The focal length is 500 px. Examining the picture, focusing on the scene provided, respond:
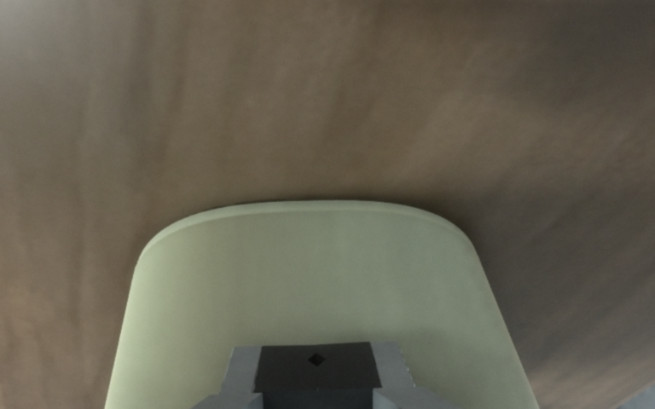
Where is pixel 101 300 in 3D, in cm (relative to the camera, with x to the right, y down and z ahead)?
(-9.0, 3.8, 19.7)

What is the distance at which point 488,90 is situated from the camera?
14.1 centimetres

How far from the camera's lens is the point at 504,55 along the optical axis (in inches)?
5.27

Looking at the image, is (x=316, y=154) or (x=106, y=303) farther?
(x=106, y=303)

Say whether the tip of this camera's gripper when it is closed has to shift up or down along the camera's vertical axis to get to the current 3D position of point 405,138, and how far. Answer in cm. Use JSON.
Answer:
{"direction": "up", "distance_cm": 5.2}

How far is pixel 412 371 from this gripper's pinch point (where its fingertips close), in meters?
0.039

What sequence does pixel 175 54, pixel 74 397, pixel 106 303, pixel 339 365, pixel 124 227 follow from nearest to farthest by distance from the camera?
pixel 339 365
pixel 175 54
pixel 124 227
pixel 106 303
pixel 74 397

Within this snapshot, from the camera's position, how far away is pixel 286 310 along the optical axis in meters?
0.134

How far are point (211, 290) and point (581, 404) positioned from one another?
0.241 meters

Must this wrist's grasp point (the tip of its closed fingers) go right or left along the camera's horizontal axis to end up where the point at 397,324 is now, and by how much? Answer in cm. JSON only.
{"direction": "right", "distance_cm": 2.1}

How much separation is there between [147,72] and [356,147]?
0.063 m

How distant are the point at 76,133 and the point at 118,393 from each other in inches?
2.94

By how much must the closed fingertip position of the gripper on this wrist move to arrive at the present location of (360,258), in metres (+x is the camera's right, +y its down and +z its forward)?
(0.012, -0.016, 0.054)

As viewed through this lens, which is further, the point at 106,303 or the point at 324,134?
the point at 106,303

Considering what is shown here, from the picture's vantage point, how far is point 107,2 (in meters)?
0.120

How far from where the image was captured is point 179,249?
157 mm

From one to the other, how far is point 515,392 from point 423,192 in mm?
67

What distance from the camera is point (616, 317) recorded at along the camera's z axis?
222 millimetres

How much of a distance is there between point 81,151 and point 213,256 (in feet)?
0.165

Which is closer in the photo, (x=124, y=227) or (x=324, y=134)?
(x=324, y=134)

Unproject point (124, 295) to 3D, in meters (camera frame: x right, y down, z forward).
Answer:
(-0.080, 0.036, 0.196)

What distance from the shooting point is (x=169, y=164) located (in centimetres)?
15.3

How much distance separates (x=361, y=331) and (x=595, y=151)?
0.096 meters

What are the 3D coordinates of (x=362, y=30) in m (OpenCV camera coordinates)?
(0.009, -0.045, 0.127)

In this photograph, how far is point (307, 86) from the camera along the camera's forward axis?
0.137 meters

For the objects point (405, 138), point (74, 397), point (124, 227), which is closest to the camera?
point (405, 138)

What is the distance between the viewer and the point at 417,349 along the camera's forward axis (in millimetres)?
127
